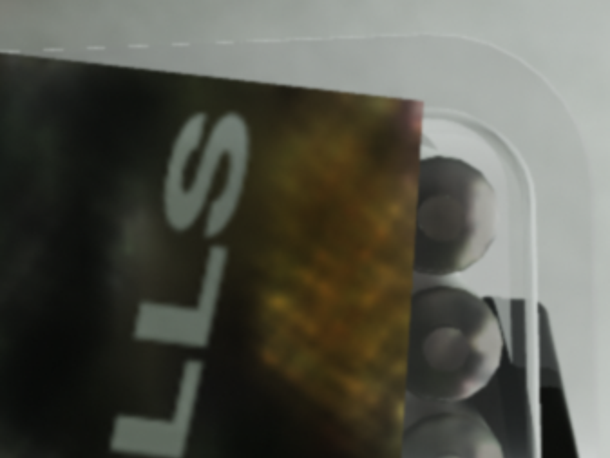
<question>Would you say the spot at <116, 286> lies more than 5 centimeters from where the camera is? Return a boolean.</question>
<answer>True</answer>
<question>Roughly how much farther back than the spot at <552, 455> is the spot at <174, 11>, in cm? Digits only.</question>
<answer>7.8</answer>
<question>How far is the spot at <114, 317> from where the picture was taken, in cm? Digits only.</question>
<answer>10.4</answer>
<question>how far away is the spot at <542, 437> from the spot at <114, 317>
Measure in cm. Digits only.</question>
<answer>3.9</answer>
